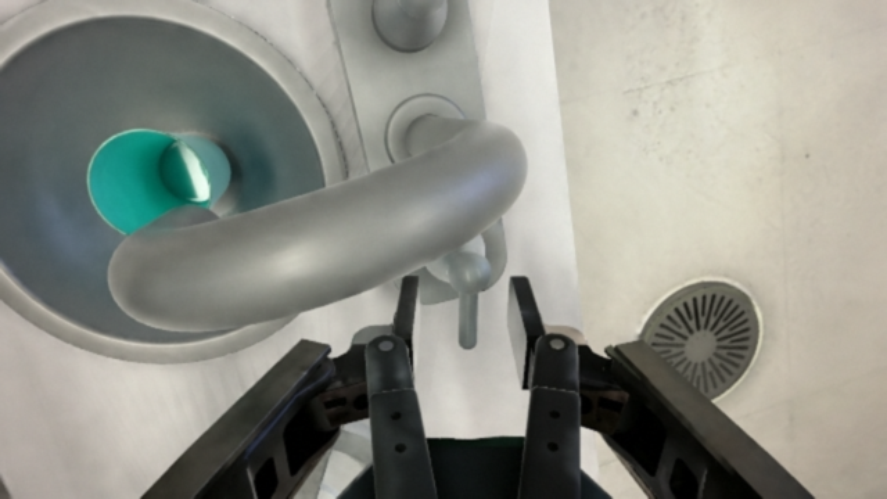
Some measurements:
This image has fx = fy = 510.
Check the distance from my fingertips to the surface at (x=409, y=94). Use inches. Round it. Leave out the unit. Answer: 4
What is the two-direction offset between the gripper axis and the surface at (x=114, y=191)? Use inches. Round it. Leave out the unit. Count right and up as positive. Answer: -6, 1
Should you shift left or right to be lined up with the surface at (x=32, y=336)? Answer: left
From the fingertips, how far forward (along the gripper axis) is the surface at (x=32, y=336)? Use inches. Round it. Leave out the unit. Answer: 1
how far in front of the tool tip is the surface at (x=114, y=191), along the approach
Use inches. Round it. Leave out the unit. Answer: 2
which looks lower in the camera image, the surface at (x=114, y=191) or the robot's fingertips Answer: the robot's fingertips
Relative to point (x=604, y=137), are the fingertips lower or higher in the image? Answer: lower
